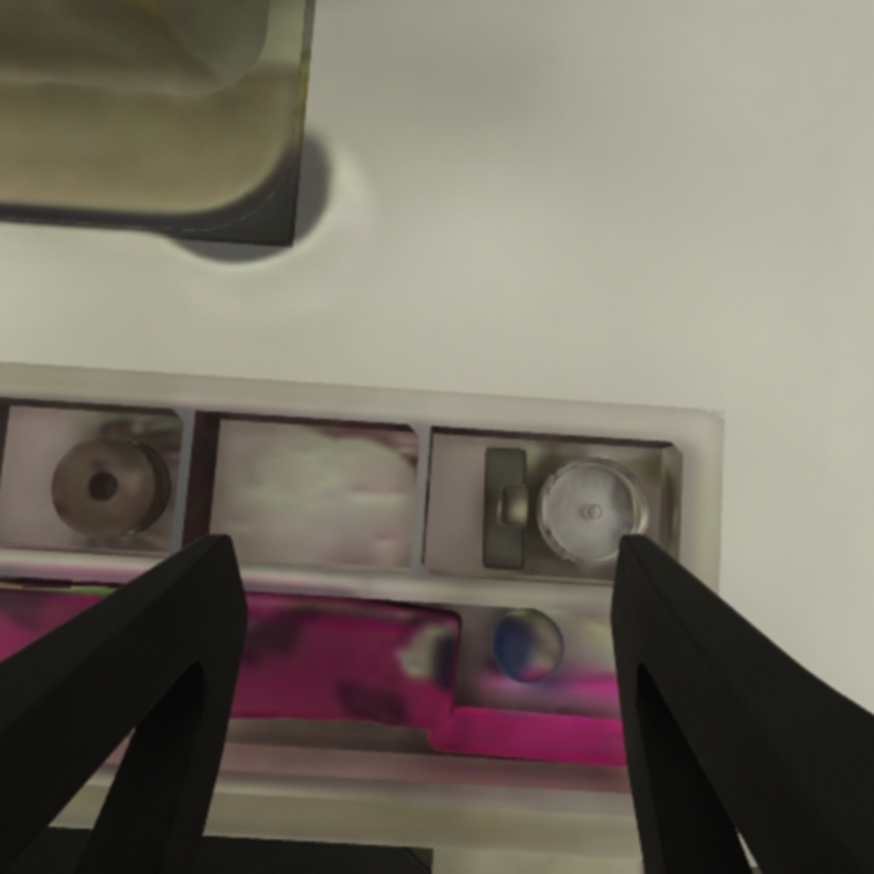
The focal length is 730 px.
[INFO] measured fingertip distance to the bobbin at 86,488: 3.6 inches
[INFO] the small round disc forward separation from fingertips along the approach axis: 1.3 inches
[INFO] fingertips to the point at 132,159 along approach axis: 3.4 inches
[INFO] lateral correction for the small round disc: right by 0.7 inches
[INFO] required lateral move for the point at 132,159: left
